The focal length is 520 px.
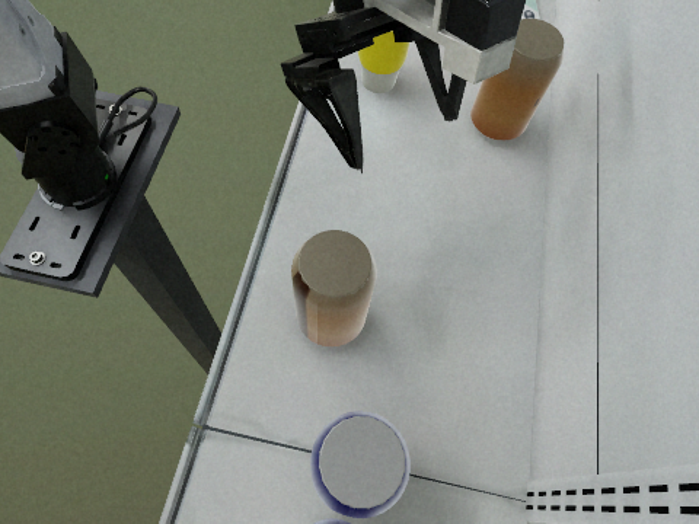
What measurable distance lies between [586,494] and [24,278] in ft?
1.600

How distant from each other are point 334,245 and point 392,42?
26.3 cm

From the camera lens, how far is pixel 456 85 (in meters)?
0.392

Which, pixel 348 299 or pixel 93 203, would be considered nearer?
pixel 348 299

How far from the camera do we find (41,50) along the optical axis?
13.80 inches

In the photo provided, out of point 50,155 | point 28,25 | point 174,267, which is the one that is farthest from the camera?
point 174,267

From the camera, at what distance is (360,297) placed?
1.244 feet

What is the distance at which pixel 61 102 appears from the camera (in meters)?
0.372

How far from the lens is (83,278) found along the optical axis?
1.545ft

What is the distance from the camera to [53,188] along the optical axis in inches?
18.16

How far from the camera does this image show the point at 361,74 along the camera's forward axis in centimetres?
59.8

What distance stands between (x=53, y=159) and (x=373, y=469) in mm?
341

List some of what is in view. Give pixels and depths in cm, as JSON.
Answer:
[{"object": "beige brown cylinder", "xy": [322, 275], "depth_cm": 37.4}]

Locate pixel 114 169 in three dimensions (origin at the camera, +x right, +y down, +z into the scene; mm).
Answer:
(-228, -89, 501)

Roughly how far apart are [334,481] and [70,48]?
368 mm

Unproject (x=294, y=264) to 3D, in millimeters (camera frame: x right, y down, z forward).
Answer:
(-41, 2, 386)

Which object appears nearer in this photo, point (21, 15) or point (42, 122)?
point (21, 15)

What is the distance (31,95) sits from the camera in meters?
0.363
